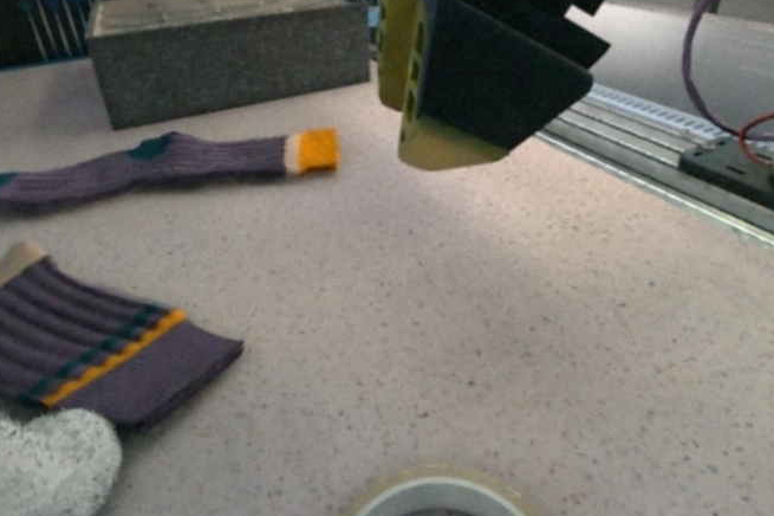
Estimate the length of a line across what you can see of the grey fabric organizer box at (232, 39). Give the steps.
Real size ≈ 31.6 cm
Endpoints: (93, 65), (368, 14)
Size in the image = √((368 - 93)² + (65 - 14)²) = 280 px
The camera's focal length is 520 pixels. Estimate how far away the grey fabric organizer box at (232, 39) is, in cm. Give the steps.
Depth = focal length · real size / size in the image = 520 · 31.6 / 280 = 58.7 cm
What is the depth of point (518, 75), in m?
0.160
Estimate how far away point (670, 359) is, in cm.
28.1
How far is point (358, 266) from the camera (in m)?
0.361
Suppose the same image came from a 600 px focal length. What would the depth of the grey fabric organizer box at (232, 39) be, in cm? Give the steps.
Depth = focal length · real size / size in the image = 600 · 31.6 / 280 = 67.7 cm
